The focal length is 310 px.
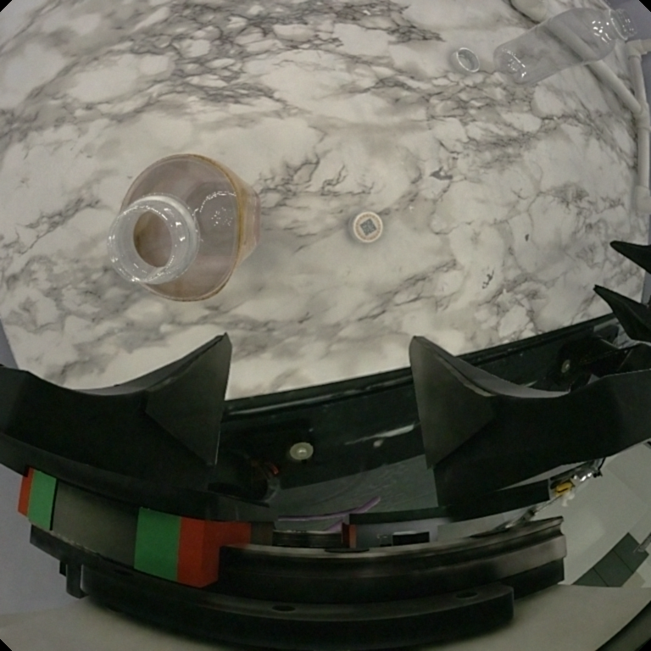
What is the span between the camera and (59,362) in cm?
25.9

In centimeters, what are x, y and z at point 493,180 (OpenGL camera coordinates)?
(19.0, 16.3, -29.0)

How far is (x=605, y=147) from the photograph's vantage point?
0.301m

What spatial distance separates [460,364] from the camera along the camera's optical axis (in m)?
0.103

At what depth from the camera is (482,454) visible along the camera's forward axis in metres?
0.077

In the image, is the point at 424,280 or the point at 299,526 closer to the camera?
the point at 424,280

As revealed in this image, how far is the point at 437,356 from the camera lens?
0.373 ft

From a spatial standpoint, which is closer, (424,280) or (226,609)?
(226,609)

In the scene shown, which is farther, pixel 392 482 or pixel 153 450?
pixel 392 482

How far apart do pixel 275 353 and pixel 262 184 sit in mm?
162

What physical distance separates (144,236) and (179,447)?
0.395ft

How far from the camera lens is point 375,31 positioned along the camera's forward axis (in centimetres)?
21.2

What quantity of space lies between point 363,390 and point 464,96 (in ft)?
1.179

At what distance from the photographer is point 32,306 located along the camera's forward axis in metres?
0.233

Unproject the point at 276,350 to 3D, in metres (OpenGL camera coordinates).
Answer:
(-0.049, -0.025, -0.307)

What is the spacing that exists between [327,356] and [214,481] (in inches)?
6.73

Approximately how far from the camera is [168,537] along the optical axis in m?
0.024
